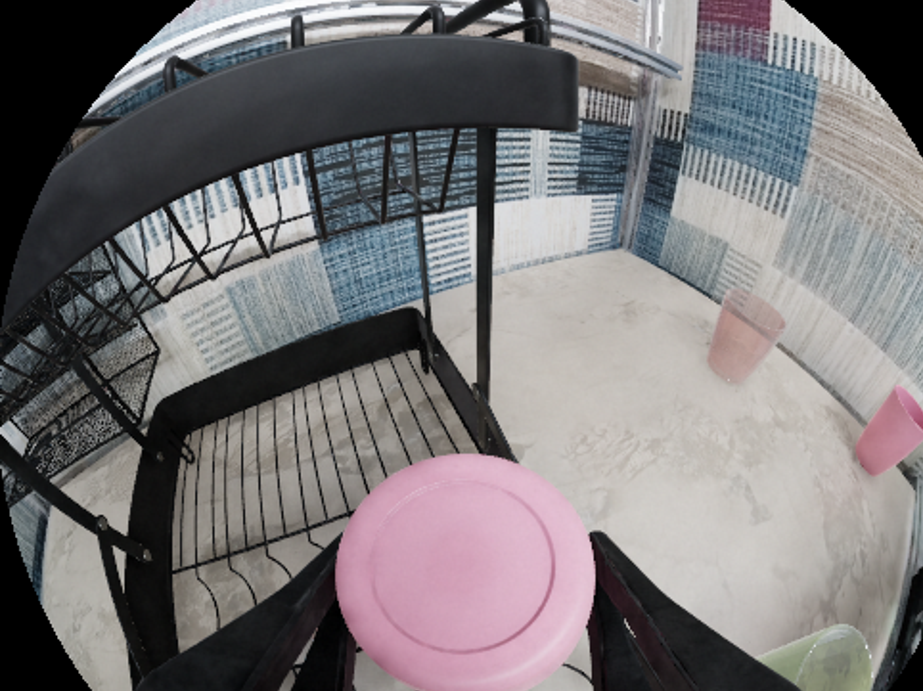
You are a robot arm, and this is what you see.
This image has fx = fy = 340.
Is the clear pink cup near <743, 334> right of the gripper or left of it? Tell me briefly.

Right, judging by the image.

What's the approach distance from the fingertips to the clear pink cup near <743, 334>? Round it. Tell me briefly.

22 cm more.

